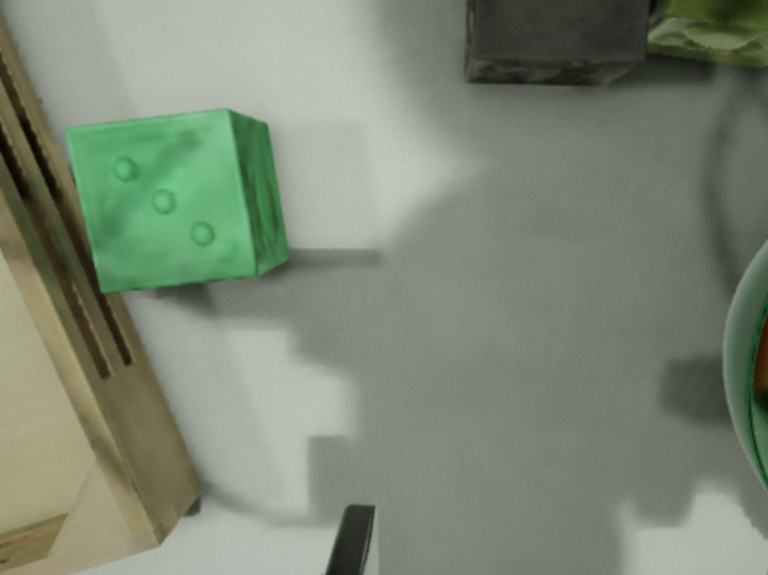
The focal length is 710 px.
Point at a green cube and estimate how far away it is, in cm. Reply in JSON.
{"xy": [144, 183], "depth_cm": 23.2}
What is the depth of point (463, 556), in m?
0.320
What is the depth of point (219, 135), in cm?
22.8
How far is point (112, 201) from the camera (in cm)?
23.4
